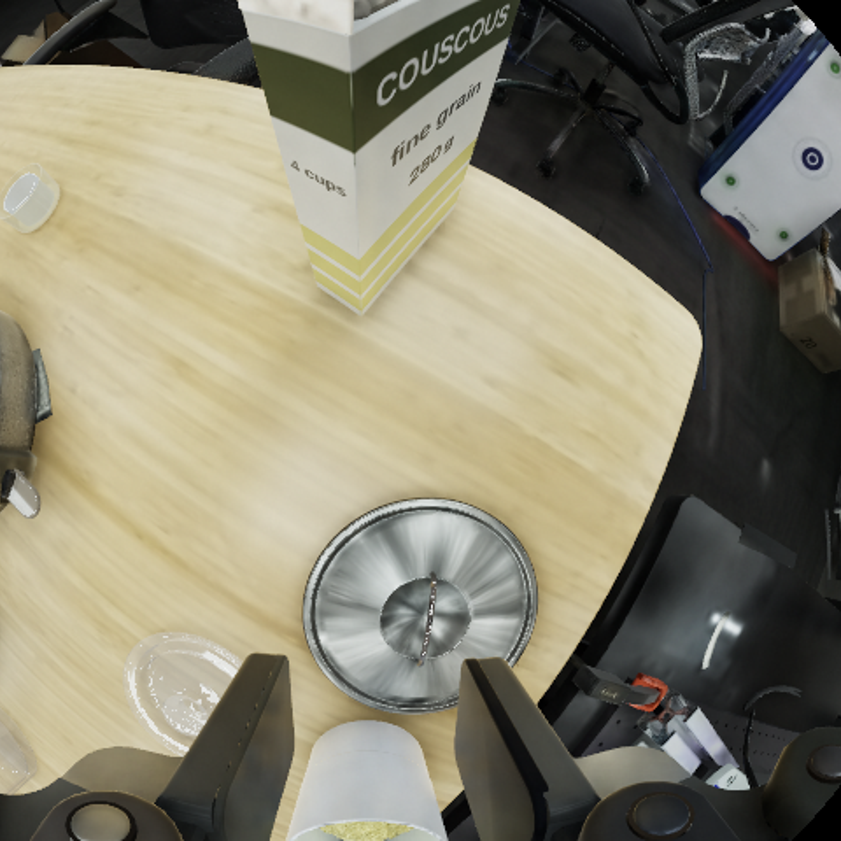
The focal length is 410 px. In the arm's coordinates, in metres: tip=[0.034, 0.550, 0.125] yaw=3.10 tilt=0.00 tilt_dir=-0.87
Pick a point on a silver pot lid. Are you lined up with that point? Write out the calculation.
Silver pot lid: pixel (393, 594)
Going straight down, the gripper lands at: (369, 551)
Offset right in the picture ~ 0.011 m
Offset up in the picture ~ -0.021 m
Picture right, in the arm's axes = (cos(yaw), sin(yaw)) = (cos(3.10), sin(3.10)) = (-0.999, 0.042)
Picture up, in the arm's axes = (-sin(yaw), cos(yaw)) = (-0.042, -0.999)
Move = offset right * picture right + offset up * picture up = 0.011 * (-0.999, 0.042) + (-0.021) * (-0.042, -0.999) = (-0.010, 0.021) m
Goal = tip + move = (0.034, 0.550) + (-0.010, 0.021) = (0.024, 0.571) m
Length of the move = sqrt((-0.010)**2 + 0.021**2) = 0.023 m
Lined up (within 0.02 m)? 0.023 >= 0.02, so no
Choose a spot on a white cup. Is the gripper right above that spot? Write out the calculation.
White cup: pixel (391, 792)
Going straight down, the gripper lands at: (369, 551)
Offset right in the picture ~ 0.009 m
Offset up in the picture ~ -0.100 m
Picture right, in the arm's axes = (cos(yaw), sin(yaw)) = (cos(3.10), sin(3.10)) = (-0.999, 0.042)
Picture up, in the arm's axes = (-sin(yaw), cos(yaw)) = (-0.042, -0.999)
Move = offset right * picture right + offset up * picture up = 0.009 * (-0.999, 0.042) + (-0.100) * (-0.042, -0.999) = (-0.005, 0.100) m
Goal = tip + move = (0.034, 0.550) + (-0.005, 0.100) = (0.029, 0.650) m
Length of the move = sqrt((-0.005)**2 + 0.100**2) = 0.100 m
Lined up (within 0.02 m)? 0.100 >= 0.02, so no
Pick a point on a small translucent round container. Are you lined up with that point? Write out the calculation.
Small translucent round container: pixel (34, 198)
Going straight down, the gripper lands at: (369, 551)
Offset right in the picture ~ -0.239 m
Offset up in the picture ~ 0.220 m
Picture right, in the arm's axes = (cos(yaw), sin(yaw)) = (cos(3.10), sin(3.10)) = (-0.999, 0.042)
Picture up, in the arm's axes = (-sin(yaw), cos(yaw)) = (-0.042, -0.999)
Move = offset right * picture right + offset up * picture up = -0.239 * (-0.999, 0.042) + 0.220 * (-0.042, -0.999) = (0.230, -0.230) m
Goal = tip + move = (0.034, 0.550) + (0.230, -0.230) = (0.264, 0.320) m
Length of the move = sqrt(0.230**2 + (-0.230)**2) = 0.325 m
Lined up (within 0.02 m)? 0.325 >= 0.02, so no
